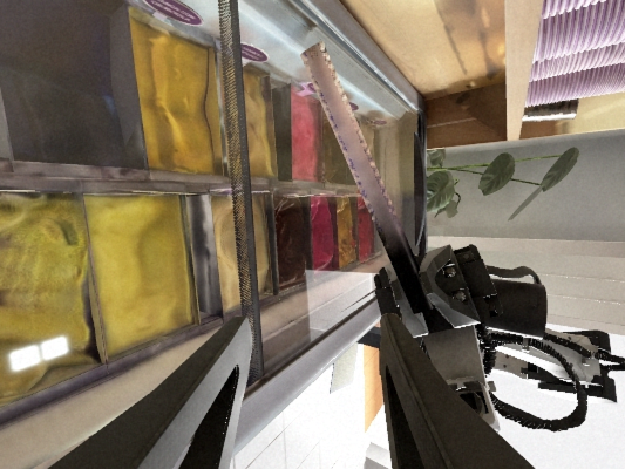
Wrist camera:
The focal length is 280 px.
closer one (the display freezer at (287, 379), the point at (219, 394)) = point at (219, 394)
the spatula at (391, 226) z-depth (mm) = 183
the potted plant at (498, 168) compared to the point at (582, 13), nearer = point at (582, 13)
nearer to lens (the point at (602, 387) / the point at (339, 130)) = point at (339, 130)
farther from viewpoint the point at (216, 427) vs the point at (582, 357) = point at (582, 357)
